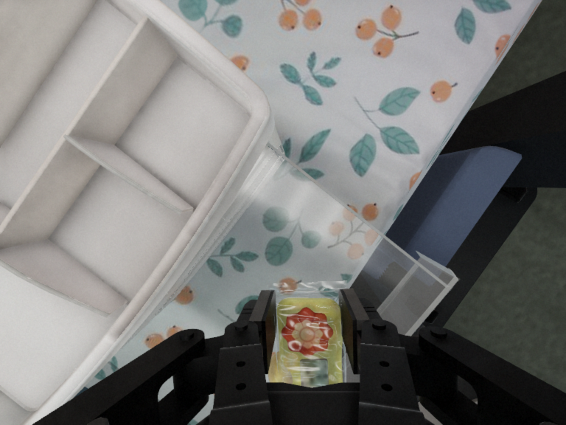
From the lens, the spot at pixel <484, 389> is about 3.1 inches away.
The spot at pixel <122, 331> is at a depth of 5.1 inches.
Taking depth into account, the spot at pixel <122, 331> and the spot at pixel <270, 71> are 11.3 inches apart.
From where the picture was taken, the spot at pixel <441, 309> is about 38.5 inches away.
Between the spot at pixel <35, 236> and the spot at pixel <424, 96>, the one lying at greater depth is the spot at pixel <424, 96>.
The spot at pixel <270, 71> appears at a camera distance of 12.7 inches.
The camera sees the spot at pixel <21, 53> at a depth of 5.0 inches.
